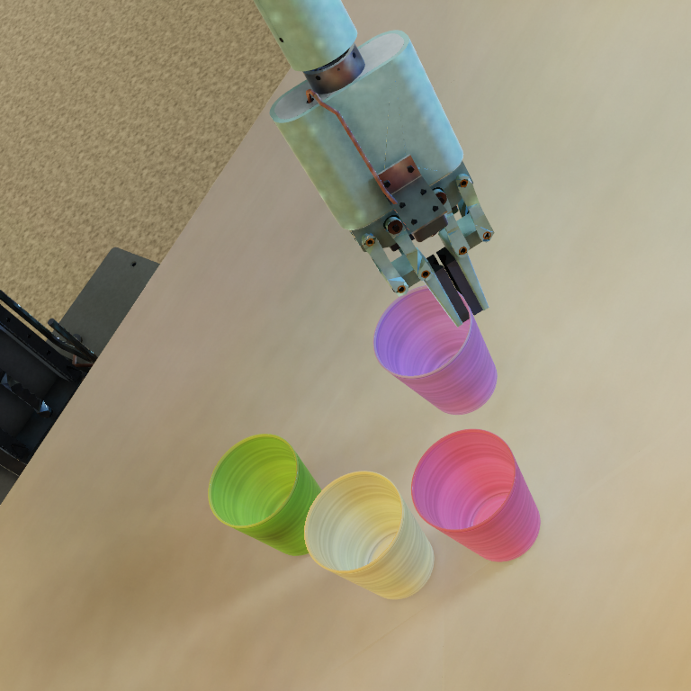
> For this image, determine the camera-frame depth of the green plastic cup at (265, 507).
roughly 104.8 cm
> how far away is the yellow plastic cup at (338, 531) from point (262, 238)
roughly 36.4 cm
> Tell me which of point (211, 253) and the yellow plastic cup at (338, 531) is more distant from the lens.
point (211, 253)
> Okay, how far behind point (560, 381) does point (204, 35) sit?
roughly 172.0 cm
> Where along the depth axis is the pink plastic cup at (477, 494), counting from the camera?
roughly 96.9 cm
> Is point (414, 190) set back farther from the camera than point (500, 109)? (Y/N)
N
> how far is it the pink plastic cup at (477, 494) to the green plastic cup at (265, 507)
roughly 17.9 cm
